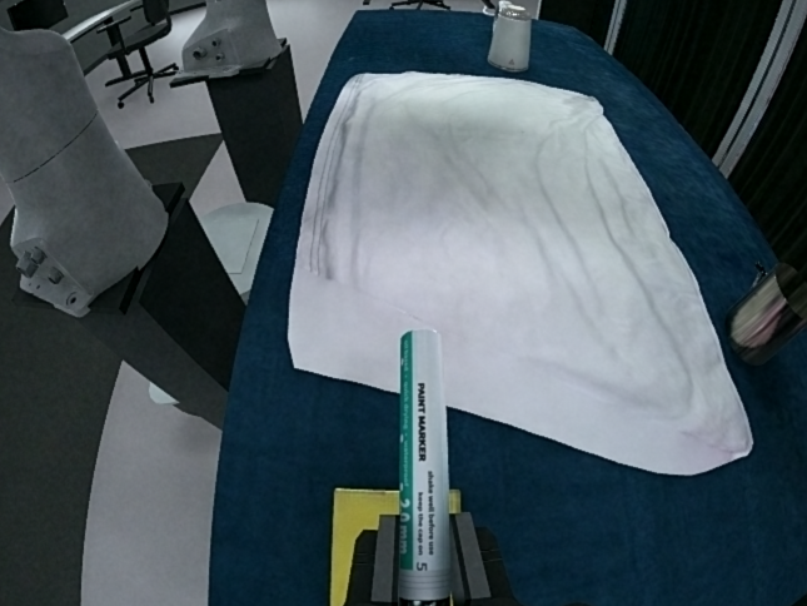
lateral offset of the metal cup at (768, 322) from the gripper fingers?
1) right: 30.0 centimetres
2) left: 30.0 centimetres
1) right: 30.0 centimetres
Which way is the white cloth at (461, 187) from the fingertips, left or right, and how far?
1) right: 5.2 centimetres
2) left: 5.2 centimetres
1) right: 5.2 centimetres
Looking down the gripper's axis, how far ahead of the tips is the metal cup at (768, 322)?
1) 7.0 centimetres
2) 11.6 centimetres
2) 11.6 centimetres
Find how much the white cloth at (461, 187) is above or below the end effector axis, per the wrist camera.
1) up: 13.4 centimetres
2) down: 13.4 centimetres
1) up: 13.4 centimetres
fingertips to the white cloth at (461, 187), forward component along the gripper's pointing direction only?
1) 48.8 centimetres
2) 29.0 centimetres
2) 29.0 centimetres
